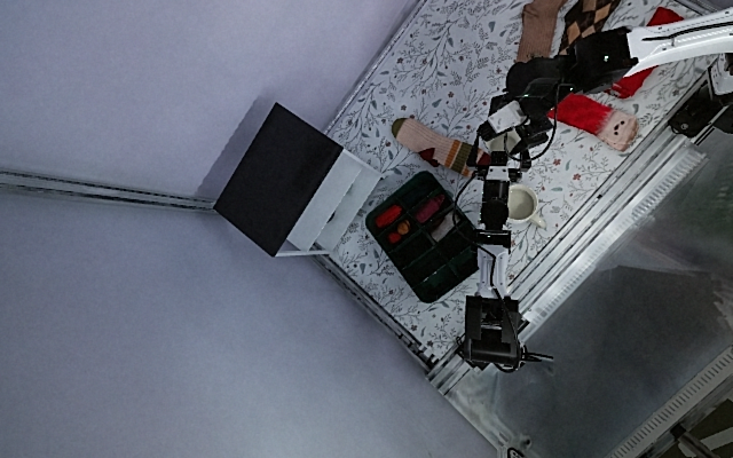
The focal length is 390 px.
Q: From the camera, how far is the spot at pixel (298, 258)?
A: 1245 mm
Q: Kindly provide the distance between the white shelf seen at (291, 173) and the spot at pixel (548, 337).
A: 787 mm
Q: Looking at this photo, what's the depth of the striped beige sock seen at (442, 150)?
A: 1130 mm
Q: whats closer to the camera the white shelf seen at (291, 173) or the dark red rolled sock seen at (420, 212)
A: the white shelf
